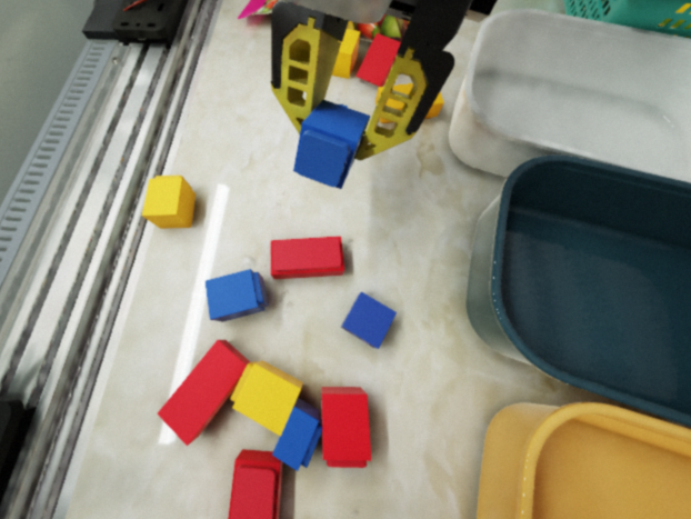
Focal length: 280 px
I'm about to grab the blue toy brick at pixel <324, 155>. How wide is it in metres?
0.033 m.
Is the blue toy brick at pixel <324, 155> or the small blue toy brick at pixel <367, 312> the nearer one?
The blue toy brick.
Check whether the width of the small blue toy brick at pixel <367, 312> is under 0.014 m. (Y/N)
N.
